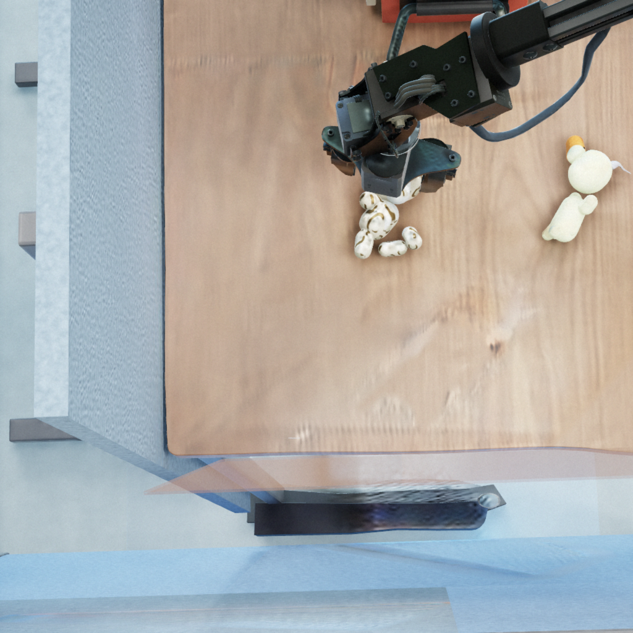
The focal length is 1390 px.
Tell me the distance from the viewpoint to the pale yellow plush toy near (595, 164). 106.2 cm
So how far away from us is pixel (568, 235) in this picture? 106.3 cm
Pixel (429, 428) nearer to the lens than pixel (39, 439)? Yes
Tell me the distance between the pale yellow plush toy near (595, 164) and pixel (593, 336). 13.2 cm
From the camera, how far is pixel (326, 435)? 106.3 cm
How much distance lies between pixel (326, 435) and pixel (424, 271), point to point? 14.9 cm
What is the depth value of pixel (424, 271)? 108.3 cm
